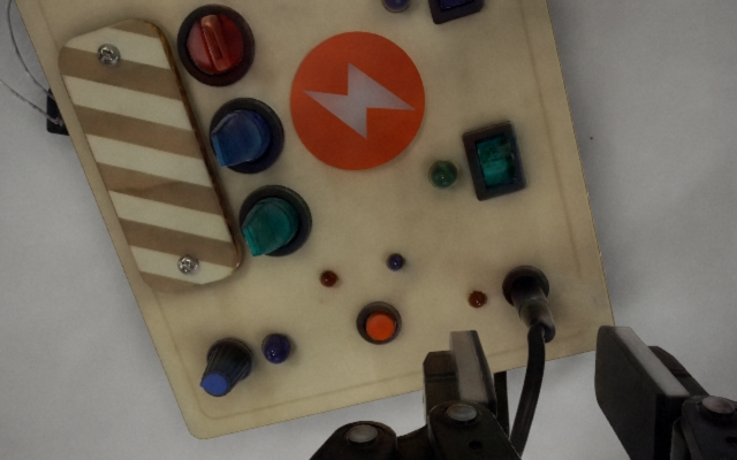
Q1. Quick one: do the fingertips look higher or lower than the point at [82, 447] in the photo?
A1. higher

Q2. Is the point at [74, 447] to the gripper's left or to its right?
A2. left

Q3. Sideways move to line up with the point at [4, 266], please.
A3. left: 18.7 cm

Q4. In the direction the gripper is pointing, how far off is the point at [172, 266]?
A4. 4.1 cm

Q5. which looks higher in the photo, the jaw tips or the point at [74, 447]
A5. the jaw tips

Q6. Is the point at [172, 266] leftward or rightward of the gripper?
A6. left

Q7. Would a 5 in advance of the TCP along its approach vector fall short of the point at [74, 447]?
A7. nope

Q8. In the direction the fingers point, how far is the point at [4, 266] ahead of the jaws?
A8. 7.8 cm

